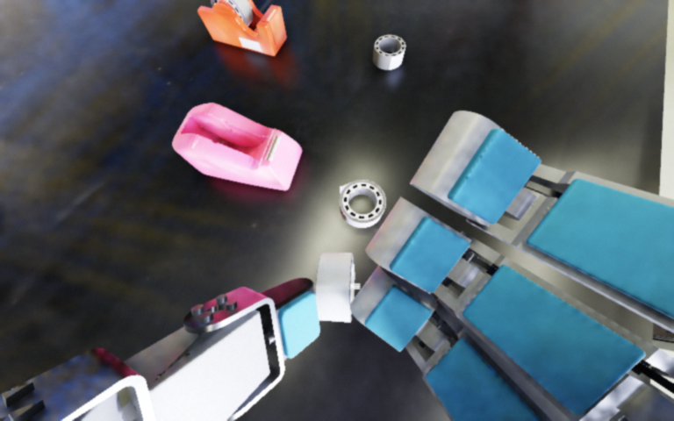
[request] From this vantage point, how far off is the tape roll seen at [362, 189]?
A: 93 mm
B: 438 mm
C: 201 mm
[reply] C
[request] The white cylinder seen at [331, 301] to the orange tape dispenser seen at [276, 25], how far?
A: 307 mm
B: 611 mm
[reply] A
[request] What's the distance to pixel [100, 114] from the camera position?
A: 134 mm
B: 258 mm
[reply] B
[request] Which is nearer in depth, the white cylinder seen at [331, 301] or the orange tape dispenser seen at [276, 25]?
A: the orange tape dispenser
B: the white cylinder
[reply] B
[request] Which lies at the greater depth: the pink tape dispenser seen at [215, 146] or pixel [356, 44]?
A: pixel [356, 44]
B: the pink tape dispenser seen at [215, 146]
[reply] A
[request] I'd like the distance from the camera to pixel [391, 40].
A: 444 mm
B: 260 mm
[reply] B
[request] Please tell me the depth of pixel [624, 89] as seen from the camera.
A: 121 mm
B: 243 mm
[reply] B
